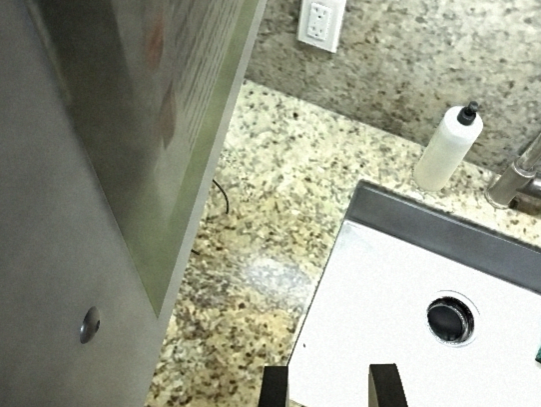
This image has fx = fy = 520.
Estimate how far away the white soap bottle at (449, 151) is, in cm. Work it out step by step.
Real size ≈ 6.0 cm
Opposite edges: (430, 140), (462, 158)
Apparent size = √((462 - 430)² + (158 - 140)²) = 37 px
Depth = focal length × real size / apparent size = 520 × 6.0 / 37 = 84.3 cm
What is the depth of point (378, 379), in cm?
14.7
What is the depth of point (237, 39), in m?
0.223
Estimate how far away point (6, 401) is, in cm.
8.1
